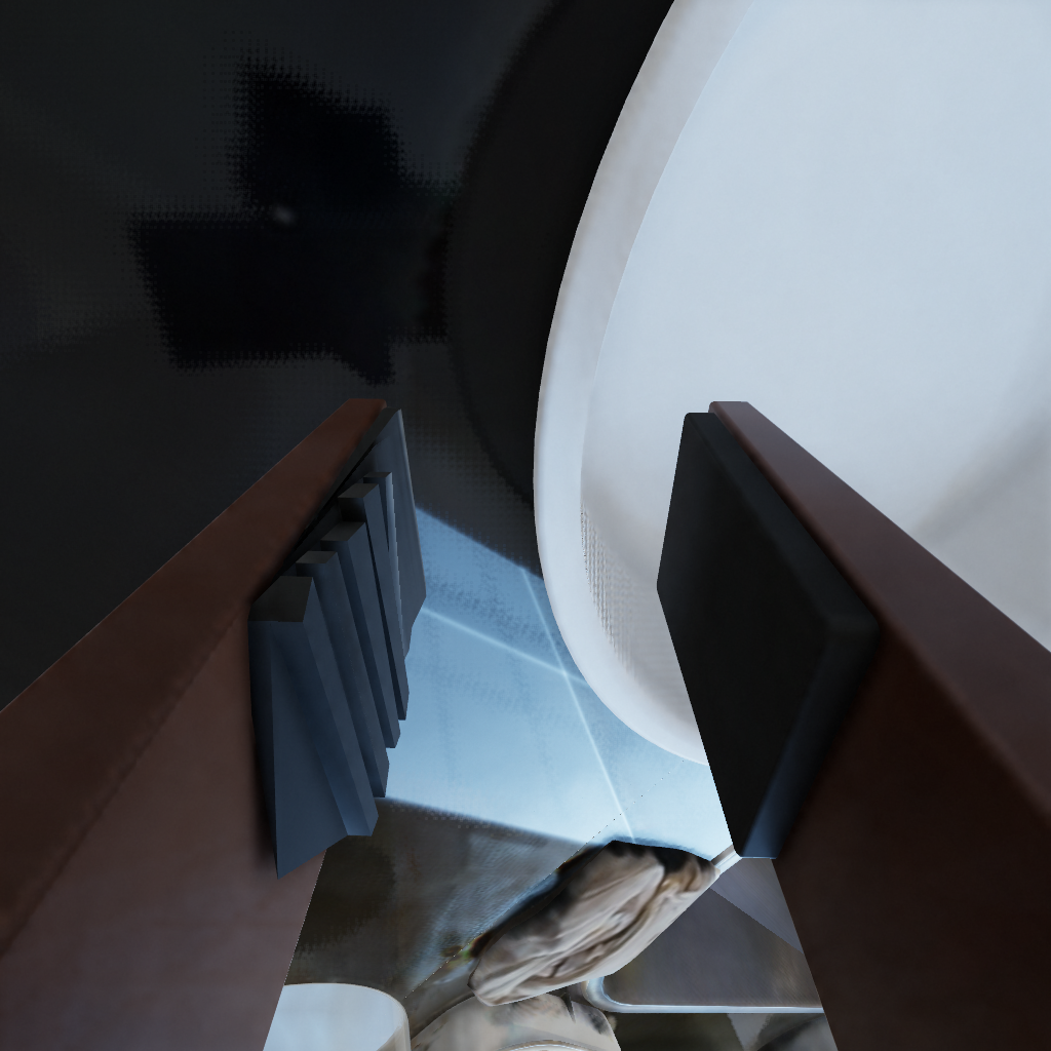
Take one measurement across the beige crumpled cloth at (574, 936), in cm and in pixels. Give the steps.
Actual size ~ 12.2 cm
Endpoints: (488, 1006), (683, 850)
Size in pixels = sqrt((683 - 488)**2 + (1006 - 850)**2) = 250 px
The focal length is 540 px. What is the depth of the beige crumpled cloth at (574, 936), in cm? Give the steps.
Distance from the camera = focal length * actual size / size in pixels = 540 * 12.2 / 250 = 26.4 cm
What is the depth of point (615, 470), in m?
0.125
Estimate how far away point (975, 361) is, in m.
0.135
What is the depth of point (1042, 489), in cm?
15.1
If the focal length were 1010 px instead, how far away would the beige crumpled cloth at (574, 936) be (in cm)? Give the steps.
Distance from the camera = focal length * actual size / size in pixels = 1010 * 12.2 / 250 = 49.3 cm
